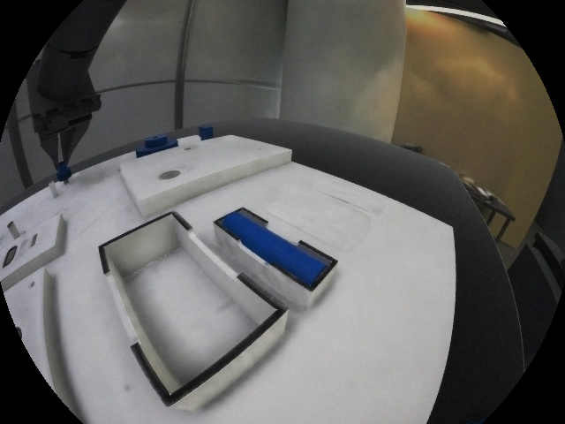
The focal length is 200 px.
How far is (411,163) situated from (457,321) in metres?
0.308

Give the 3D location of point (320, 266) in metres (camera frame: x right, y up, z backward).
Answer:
(0.013, -0.019, -0.068)

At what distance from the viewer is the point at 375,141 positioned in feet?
1.383

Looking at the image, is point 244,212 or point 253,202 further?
point 253,202

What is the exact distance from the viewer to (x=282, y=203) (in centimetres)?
13.2

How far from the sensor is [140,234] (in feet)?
0.227

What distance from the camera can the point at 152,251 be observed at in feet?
0.251

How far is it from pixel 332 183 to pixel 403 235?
77mm

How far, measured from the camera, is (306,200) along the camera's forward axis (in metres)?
0.138

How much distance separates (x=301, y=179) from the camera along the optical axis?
0.168m

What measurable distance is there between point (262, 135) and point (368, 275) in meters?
0.325

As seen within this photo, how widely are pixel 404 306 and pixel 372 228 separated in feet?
0.183

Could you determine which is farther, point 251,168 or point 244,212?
point 251,168

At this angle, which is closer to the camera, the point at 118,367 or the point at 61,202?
the point at 118,367

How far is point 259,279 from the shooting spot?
7.9 cm

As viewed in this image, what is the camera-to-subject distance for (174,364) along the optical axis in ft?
0.144

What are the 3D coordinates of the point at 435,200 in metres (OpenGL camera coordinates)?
(0.169, 0.012, -0.176)

